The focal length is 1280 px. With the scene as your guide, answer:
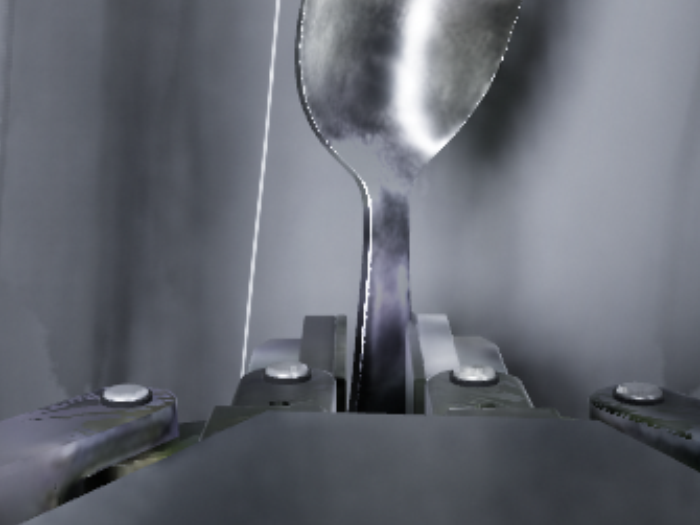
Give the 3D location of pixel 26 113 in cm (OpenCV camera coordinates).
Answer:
(-4.4, -2.0, 17.2)

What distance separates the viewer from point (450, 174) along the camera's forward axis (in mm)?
254

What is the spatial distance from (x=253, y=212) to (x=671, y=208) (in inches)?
3.15

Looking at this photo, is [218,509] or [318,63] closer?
[218,509]

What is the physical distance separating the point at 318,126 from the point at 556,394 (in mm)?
92

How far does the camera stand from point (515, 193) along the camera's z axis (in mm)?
251

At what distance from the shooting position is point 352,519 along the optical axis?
5.2 centimetres

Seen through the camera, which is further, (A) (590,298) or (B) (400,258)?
(A) (590,298)

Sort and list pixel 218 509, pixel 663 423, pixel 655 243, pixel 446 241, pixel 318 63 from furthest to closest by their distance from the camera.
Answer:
pixel 446 241
pixel 655 243
pixel 318 63
pixel 663 423
pixel 218 509

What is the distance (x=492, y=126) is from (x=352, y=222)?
0.111 ft

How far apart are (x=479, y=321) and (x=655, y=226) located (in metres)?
0.045

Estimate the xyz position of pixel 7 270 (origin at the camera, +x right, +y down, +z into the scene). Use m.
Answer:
(-0.046, 0.001, 0.173)

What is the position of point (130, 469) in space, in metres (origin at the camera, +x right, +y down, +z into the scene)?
(-0.025, 0.023, 0.144)

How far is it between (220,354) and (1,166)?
9.4 centimetres

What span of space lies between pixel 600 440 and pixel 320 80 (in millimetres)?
126

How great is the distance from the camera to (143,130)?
0.226 metres

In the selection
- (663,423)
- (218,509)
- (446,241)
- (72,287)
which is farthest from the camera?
(446,241)

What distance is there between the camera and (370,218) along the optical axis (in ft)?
0.614

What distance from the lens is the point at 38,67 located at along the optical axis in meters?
0.175

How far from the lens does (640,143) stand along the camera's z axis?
0.231m

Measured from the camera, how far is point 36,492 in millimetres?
131

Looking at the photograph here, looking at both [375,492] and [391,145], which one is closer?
[375,492]

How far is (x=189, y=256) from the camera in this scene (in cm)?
24.3
